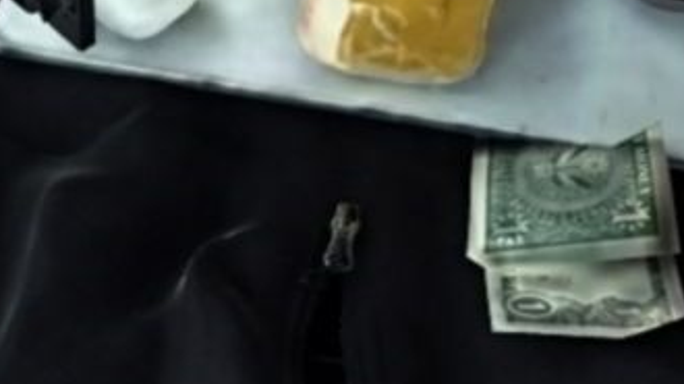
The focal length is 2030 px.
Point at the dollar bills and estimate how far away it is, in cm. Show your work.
Location: (550, 264)
Opposite edges: (468, 243), (677, 226)
Size in pixels = sqrt((677 - 468)^2 + (243 - 226)^2) = 210 px
Real size ≈ 7.0 cm
Distance from the camera = focal length * real size / size in pixels = 2030 * 7.0 / 210 = 67.7 cm
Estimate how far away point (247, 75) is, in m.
0.744
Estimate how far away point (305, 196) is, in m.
0.724
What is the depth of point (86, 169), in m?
0.727
